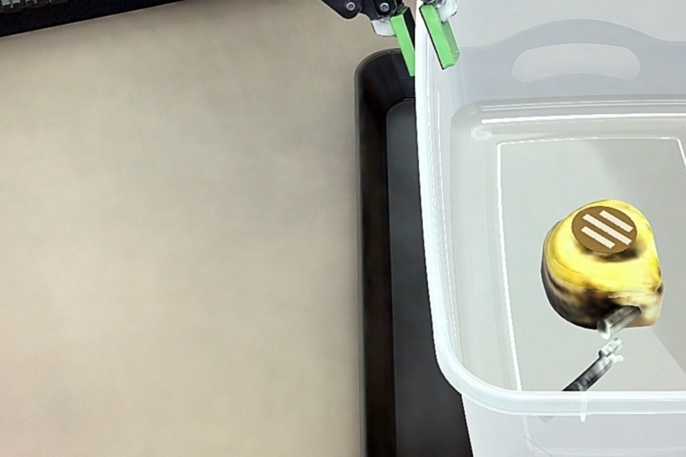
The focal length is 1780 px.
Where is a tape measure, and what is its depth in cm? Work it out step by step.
Pixel: (589, 255)
Endpoints: (585, 205), (614, 334)
Size in pixels = sqrt((614 - 585)**2 + (334 - 205)**2) = 132 px
Actual size ~ 7.5 cm
Distance = focal length * actual size / size in pixels = 1780 * 7.5 / 132 = 101.1 cm
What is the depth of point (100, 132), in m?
1.143
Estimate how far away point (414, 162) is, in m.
1.107
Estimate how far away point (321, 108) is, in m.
1.149
